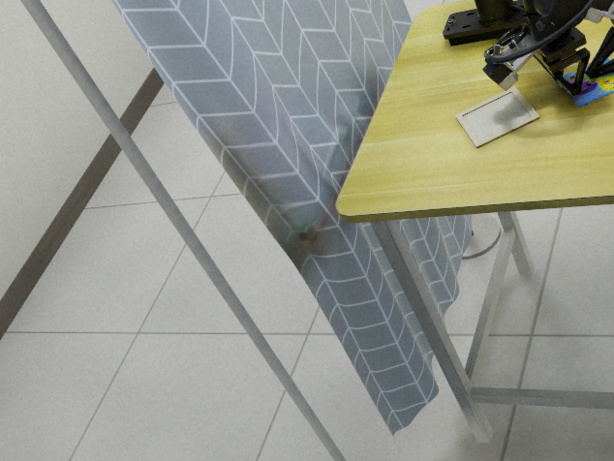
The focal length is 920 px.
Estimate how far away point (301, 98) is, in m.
1.589
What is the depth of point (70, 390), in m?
2.764
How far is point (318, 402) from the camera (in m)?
2.292
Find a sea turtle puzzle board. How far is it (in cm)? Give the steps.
Position in the image: (502, 113)
Edges: (465, 132), (527, 102)
Size in pixels = √((527 − 465)² + (132 − 102)²) = 69 px
Actual size ≈ 10.9 cm
Distance from the camera = focal length × actual size / size in pixels = 920 × 10.9 / 69 = 145.3 cm
